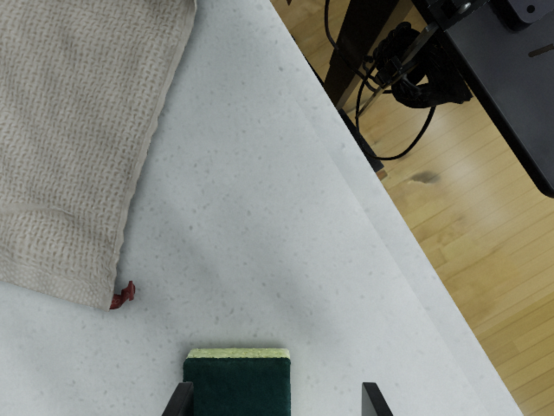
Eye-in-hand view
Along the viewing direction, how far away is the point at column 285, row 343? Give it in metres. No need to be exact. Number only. 0.19
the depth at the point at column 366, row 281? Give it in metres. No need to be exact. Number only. 0.19
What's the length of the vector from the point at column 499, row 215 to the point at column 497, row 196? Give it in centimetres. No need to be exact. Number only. 7
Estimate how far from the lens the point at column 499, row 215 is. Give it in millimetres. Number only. 1011
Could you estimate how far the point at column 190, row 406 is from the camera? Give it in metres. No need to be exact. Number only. 0.13
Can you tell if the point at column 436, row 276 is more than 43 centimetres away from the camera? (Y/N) N
